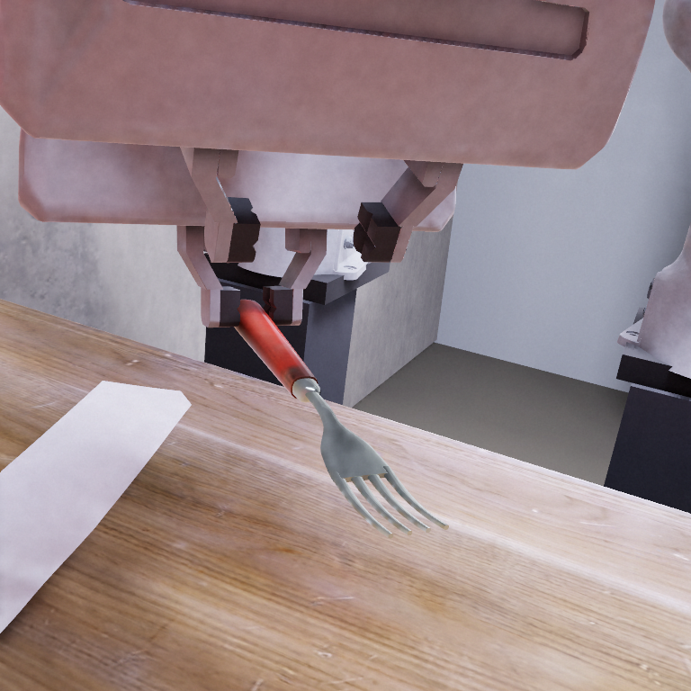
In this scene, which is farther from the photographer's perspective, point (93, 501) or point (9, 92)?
point (93, 501)

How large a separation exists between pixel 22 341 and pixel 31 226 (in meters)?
0.60

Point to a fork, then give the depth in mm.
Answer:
[294, 373], 298 mm

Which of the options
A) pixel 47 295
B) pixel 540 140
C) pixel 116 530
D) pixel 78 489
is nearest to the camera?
pixel 540 140

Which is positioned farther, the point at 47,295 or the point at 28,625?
the point at 47,295

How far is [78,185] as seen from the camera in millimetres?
304

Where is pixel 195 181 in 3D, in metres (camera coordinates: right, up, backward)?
(-0.047, 0.051, -0.235)

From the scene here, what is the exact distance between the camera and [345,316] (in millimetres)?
989

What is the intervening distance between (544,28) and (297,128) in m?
0.08

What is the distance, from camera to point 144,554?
0.42 m

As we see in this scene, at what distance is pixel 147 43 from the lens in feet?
0.65

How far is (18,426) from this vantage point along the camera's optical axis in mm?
534

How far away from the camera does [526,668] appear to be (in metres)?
0.37

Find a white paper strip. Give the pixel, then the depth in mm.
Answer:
(62,470), 485 mm

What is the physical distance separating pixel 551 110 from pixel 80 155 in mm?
182

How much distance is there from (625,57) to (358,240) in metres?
0.11

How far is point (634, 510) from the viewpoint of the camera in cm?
52.2

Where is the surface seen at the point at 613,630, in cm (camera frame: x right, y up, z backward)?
(14.3, -15.2, -40.3)

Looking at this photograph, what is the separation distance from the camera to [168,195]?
1.045 ft
